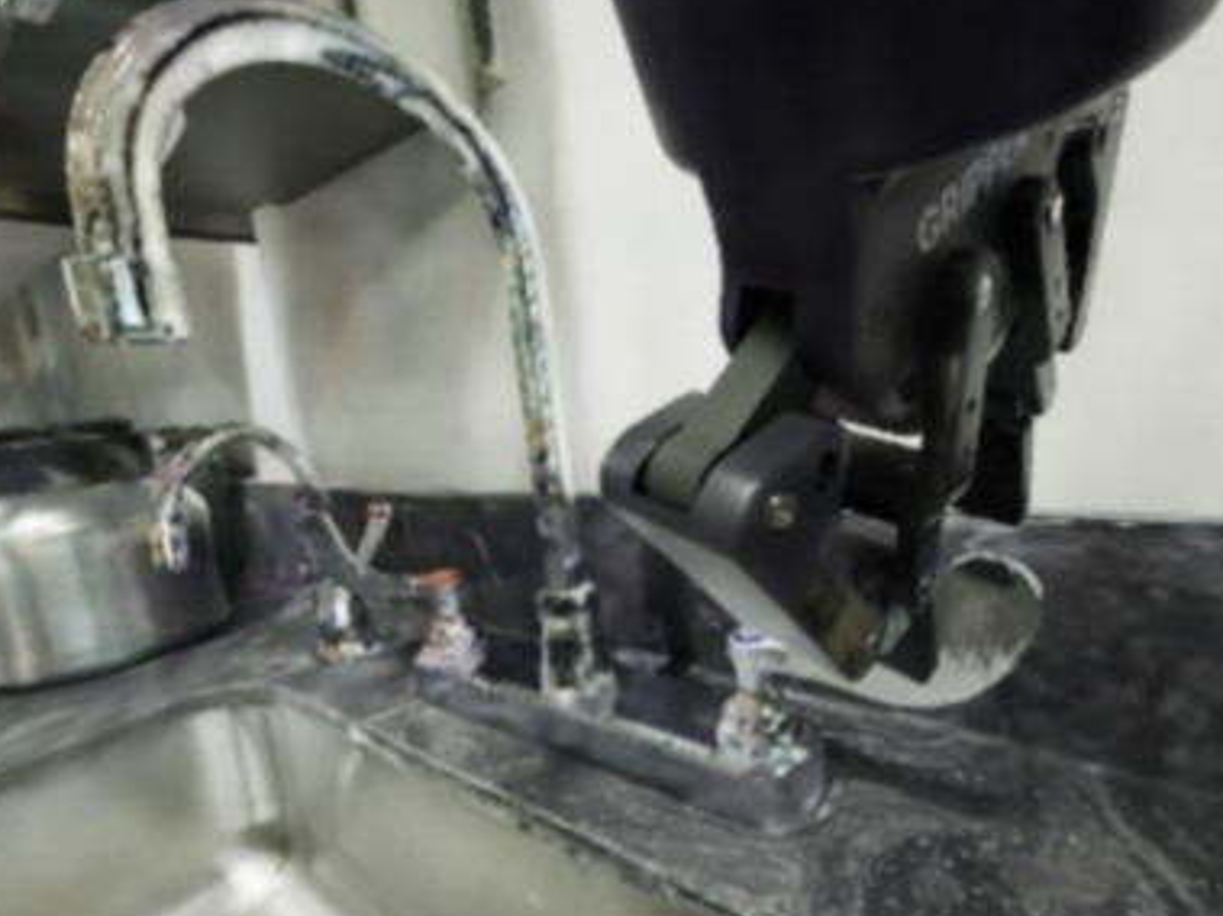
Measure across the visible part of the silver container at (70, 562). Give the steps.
Actual span ≈ 18.0 cm
Endpoints: (39, 423), (96, 677)
Span in the image = √((96 − 39)² + (677 − 423)²) = 260 px
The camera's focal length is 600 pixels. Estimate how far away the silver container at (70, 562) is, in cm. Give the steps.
Distance = focal length × actual span / span in the image = 600 × 18.0 / 260 = 41.5 cm
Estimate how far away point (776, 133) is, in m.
0.07
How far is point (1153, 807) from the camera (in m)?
0.21
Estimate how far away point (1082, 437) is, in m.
0.23
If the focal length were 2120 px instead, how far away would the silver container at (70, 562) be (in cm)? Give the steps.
Distance = focal length × actual span / span in the image = 2120 × 18.0 / 260 = 146.8 cm
